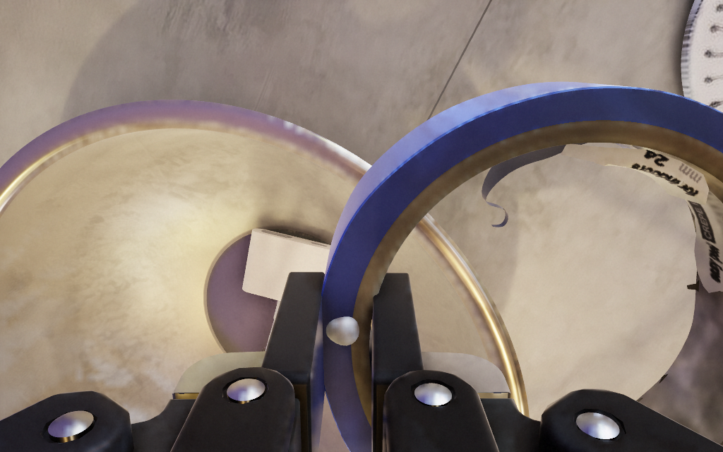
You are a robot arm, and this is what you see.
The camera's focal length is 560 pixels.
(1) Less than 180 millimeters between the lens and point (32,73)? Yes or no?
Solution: no
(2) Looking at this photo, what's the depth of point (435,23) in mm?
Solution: approximately 201 millimeters
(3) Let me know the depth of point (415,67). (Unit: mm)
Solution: approximately 207 millimeters
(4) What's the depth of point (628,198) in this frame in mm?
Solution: approximately 204 millimeters
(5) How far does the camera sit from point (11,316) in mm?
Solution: approximately 211 millimeters
